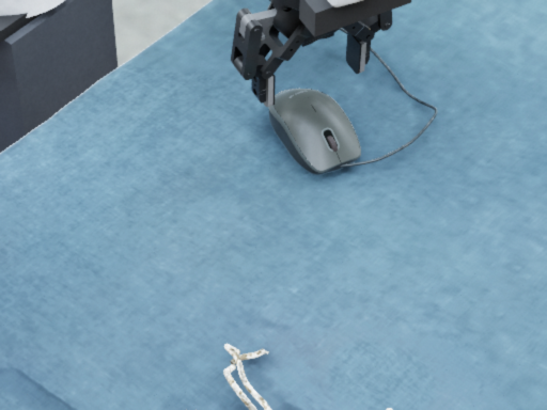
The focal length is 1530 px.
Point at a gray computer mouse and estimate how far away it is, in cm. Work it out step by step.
Pixel: (309, 138)
Edge pixels: (285, 148), (342, 109)
Span in the image = √((342 - 285)² + (148 - 109)²) = 69 px
Actual span ≈ 6.4 cm
Depth = focal length × actual span / span in the image = 1530 × 6.4 / 69 = 141.9 cm
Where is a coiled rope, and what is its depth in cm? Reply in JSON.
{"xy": [227, 373], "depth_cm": 117.6}
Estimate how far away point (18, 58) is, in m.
1.523
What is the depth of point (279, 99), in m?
1.414
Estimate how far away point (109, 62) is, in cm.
165.4
